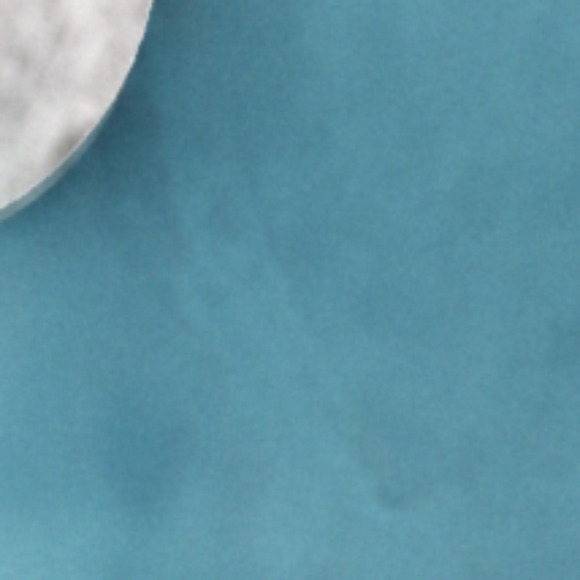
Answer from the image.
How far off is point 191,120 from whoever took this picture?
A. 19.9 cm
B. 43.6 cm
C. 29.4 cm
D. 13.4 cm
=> D
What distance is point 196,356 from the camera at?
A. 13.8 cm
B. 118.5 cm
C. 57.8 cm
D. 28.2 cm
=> A
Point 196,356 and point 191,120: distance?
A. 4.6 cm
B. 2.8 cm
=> B
